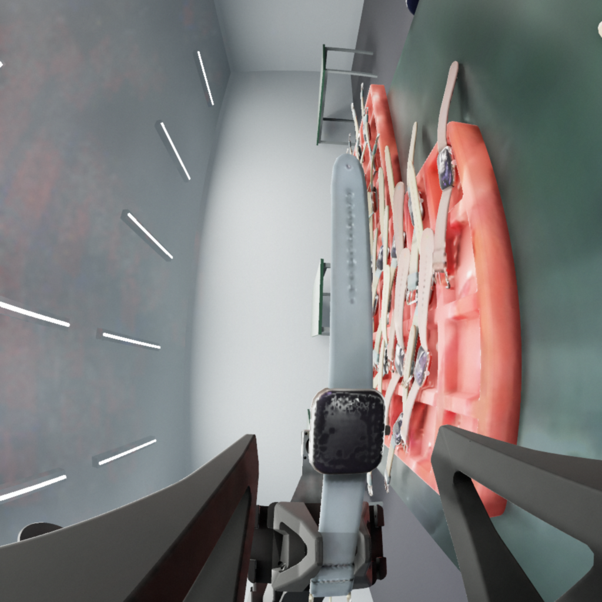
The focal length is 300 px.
Comparing how far the pink watch at pixel (450, 169) and the cream watch at pixel (418, 227) are from the camera, the farther is the cream watch.
The extra depth of the spot at (376, 122) over the spot at (475, 580) is 47.1 cm.
In camera coordinates, the spot at (484, 375) has a depth of 18.5 cm.
